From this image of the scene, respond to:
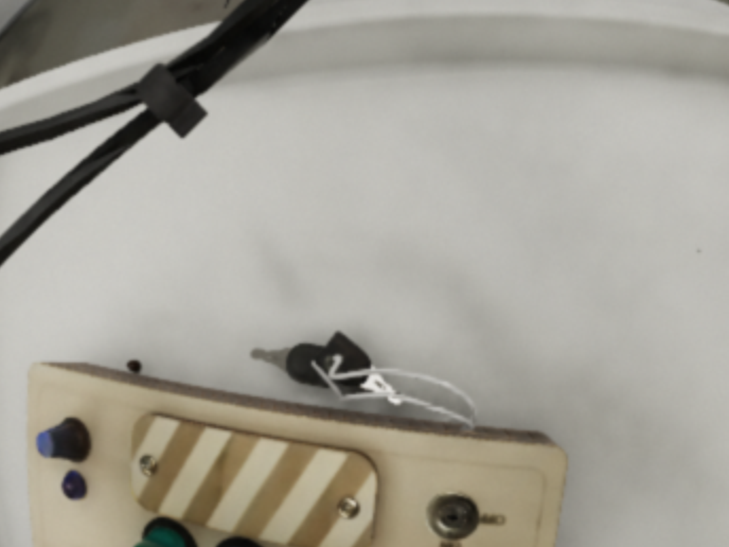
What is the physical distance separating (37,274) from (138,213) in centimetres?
6.3

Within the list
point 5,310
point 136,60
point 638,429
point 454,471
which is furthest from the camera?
point 5,310

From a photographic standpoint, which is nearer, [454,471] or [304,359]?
[454,471]

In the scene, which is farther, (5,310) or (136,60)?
(5,310)

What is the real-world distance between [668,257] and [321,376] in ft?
0.44

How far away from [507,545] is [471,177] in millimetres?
127

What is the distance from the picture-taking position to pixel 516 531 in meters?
0.13

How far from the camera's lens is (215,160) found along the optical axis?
196mm

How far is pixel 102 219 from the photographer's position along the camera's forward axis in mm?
201

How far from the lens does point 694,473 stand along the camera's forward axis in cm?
15.0

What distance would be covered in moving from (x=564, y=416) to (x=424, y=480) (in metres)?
0.06

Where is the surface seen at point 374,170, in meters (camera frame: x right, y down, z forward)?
(0.003, -0.038, 0.185)

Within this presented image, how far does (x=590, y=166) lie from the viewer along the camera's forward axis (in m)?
0.17

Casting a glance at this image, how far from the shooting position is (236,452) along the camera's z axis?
14.2 centimetres

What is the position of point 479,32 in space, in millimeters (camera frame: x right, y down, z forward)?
(40, -91, 170)

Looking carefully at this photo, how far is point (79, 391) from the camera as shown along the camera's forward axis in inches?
6.22

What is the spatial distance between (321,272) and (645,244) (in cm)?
12.0

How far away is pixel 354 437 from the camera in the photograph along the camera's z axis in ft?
0.46

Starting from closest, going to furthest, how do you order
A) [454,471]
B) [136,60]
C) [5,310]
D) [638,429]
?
[454,471]
[638,429]
[136,60]
[5,310]

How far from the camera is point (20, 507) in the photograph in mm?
190

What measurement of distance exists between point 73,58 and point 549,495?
148.0 centimetres

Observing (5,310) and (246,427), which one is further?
(5,310)

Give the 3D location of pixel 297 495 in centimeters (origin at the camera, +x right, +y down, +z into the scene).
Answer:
(-2.1, 6.4, 13.7)
